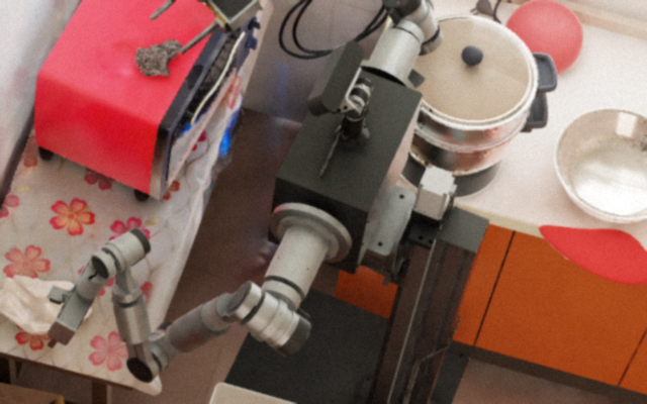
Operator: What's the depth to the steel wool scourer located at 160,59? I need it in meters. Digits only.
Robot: 3.83
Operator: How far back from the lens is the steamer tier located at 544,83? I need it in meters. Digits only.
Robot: 3.95
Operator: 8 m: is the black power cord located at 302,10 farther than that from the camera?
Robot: no
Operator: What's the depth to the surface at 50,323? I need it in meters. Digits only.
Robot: 3.81
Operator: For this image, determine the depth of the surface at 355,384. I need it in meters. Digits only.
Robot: 4.34
